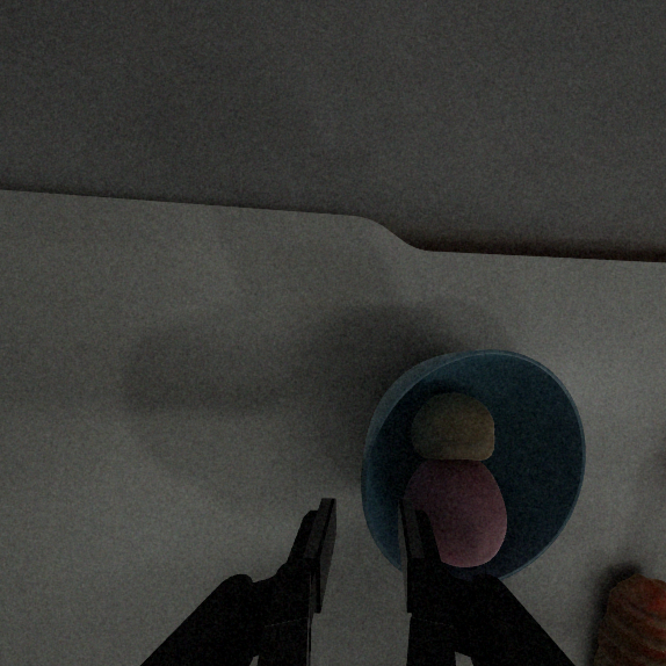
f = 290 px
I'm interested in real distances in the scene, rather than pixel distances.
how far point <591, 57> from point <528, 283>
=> 199 mm
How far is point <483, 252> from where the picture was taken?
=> 347 mm
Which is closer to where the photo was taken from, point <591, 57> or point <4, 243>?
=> point <591, 57>
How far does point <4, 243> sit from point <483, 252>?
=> 427 mm
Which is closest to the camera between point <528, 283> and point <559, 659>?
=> point <559, 659>
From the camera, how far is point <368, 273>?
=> 226 mm
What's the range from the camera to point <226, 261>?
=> 221 mm
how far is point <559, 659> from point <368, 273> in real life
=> 208 mm
